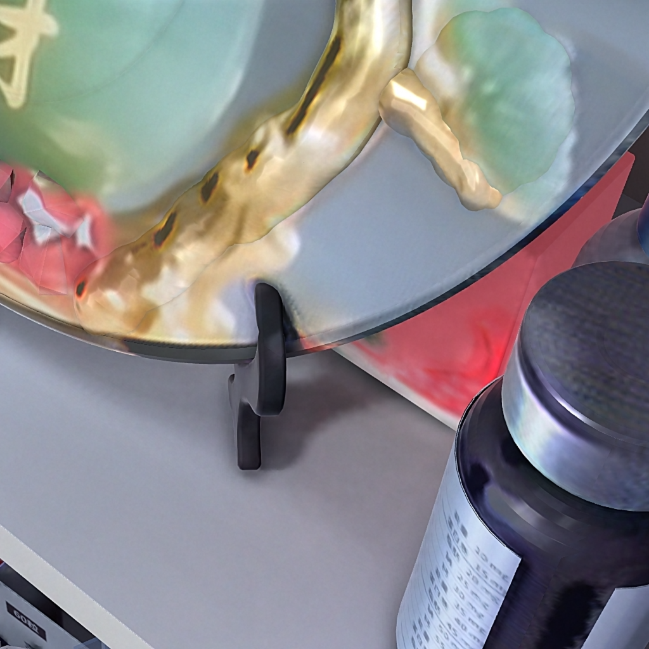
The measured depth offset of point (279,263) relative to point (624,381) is 3 inches.
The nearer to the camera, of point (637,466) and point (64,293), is point (637,466).
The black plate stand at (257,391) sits 11 inches from the camera.
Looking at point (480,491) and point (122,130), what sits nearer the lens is point (480,491).
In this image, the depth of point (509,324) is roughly 12 inches.
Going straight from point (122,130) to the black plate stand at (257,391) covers 3 inches.
